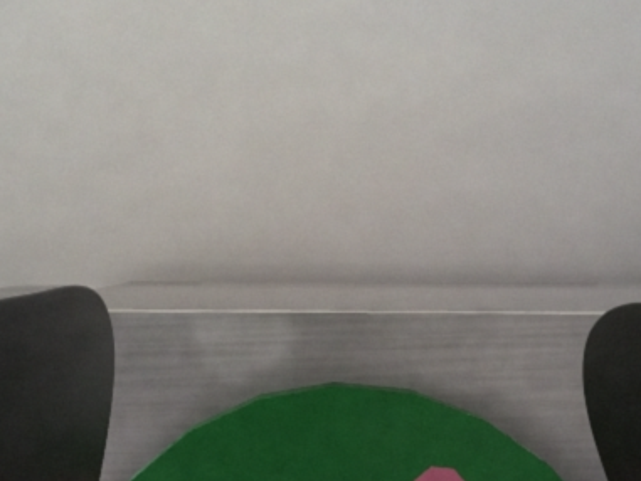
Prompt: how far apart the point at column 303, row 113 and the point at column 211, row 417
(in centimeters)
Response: 13.0 centimetres

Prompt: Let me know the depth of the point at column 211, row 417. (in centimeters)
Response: 12.4 centimetres

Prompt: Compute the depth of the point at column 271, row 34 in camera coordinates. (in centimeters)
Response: 22.1 centimetres

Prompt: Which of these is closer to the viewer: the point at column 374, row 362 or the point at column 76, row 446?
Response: the point at column 76, row 446

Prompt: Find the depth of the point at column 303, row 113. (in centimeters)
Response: 22.1 centimetres

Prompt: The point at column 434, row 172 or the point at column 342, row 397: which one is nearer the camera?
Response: the point at column 342, row 397

